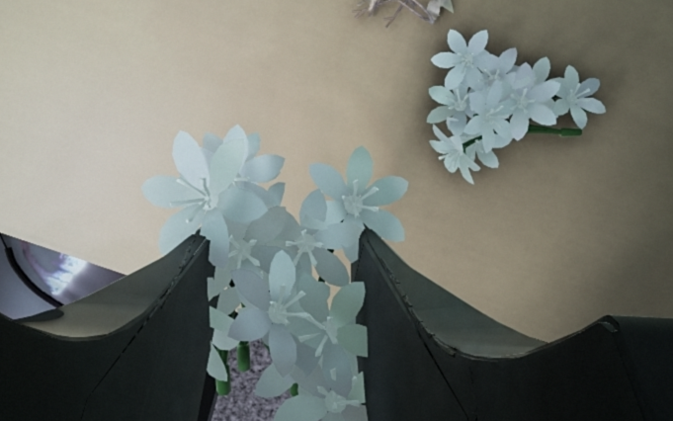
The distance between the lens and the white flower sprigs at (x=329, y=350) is thirteen centimetres.
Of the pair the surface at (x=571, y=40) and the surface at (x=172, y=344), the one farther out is the surface at (x=571, y=40).
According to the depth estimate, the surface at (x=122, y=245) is twenty-seven centimetres from the camera.
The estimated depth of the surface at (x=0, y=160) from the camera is twenty-six centimetres.
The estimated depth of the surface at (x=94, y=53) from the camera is twenty-five centimetres.
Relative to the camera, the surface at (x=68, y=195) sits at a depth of twenty-six centimetres.
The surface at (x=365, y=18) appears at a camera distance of twenty-five centimetres.
